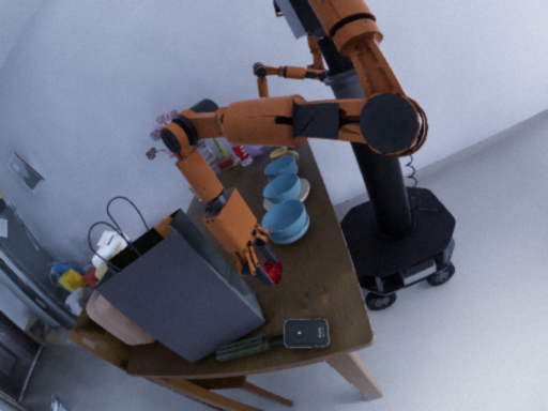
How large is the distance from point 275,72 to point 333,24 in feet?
2.885

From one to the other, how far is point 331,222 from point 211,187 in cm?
44.4

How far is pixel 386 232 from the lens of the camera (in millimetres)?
985

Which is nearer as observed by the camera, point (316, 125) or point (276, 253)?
point (316, 125)

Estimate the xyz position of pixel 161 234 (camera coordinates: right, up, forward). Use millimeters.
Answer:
(-246, -64, 512)

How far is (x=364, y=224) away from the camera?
1130 millimetres

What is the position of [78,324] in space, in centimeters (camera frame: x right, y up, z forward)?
(-71.5, -43.7, 65.7)

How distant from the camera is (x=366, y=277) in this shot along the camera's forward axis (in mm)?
1060

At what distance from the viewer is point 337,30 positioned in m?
0.237

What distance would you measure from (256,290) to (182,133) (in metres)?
0.471

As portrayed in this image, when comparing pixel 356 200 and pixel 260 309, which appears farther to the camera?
pixel 356 200

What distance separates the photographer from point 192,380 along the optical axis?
79.7 centimetres

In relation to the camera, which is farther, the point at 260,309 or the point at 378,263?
the point at 378,263

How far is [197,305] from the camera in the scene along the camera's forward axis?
1.576 feet

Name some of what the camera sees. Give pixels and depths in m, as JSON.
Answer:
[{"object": "black paper bag", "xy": [214, 311], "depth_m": 0.500}, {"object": "blue bowl", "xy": [287, 218], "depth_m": 0.819}]

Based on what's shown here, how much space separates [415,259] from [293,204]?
20.62 inches

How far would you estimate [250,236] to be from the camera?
47.2cm

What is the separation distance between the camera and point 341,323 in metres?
0.472
